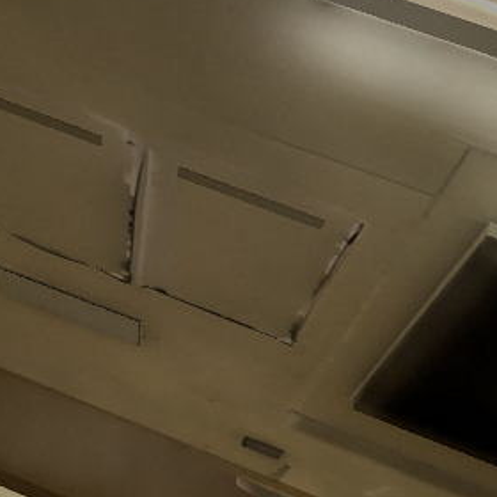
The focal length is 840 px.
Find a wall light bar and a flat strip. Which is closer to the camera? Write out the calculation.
Wall light bar: at (393, 4), depth: about 53.9 cm
Flat strip: at (181, 173), depth: about 79.0 cm
Comparison: 53.9 < 79.0
Closer: wall light bar
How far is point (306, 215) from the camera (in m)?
0.774
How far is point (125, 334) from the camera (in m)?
1.158
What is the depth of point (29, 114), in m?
0.805
